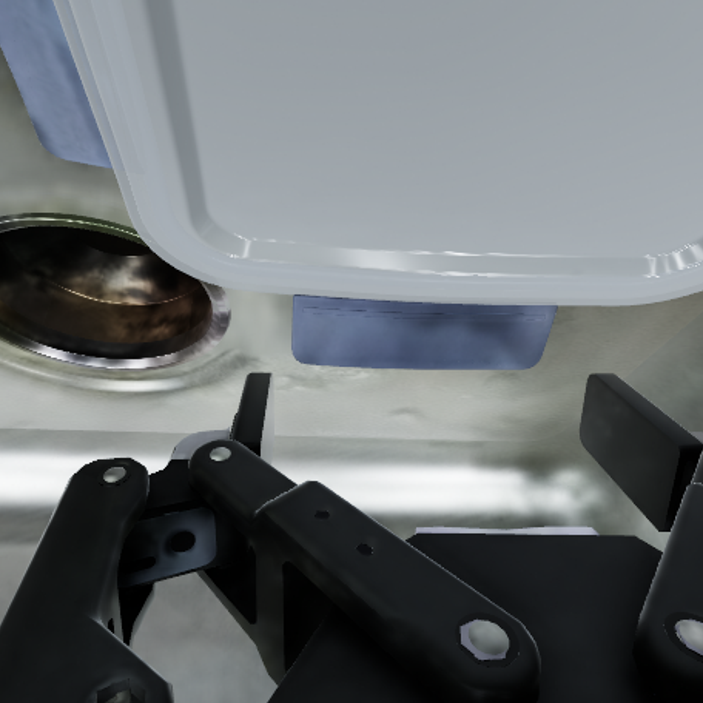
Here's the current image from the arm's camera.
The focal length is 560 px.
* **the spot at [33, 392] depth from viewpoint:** 23 centimeters.
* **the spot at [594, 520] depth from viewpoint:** 29 centimeters.
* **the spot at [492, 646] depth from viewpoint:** 7 centimeters.
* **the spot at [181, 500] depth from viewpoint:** 10 centimeters.
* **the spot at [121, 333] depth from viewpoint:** 22 centimeters.
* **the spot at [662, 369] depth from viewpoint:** 22 centimeters.
